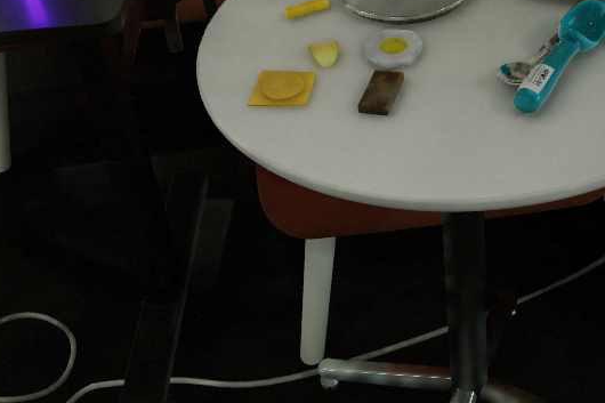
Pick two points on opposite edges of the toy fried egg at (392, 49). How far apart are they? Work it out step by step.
Real span ≈ 6.3 cm
Opposite edges: (364, 49), (421, 49)
Span in pixels = 421 - 364 = 57 px
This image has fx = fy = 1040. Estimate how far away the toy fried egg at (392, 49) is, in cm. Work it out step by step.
Depth = focal length × real span / span in pixels = 1040 × 6.3 / 57 = 114.9 cm
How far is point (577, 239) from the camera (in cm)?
189.1
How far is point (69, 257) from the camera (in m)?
2.077
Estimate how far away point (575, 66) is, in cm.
109.6
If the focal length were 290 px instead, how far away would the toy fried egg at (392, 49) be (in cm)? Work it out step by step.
Depth = focal length × real span / span in pixels = 290 × 6.3 / 57 = 32.1 cm
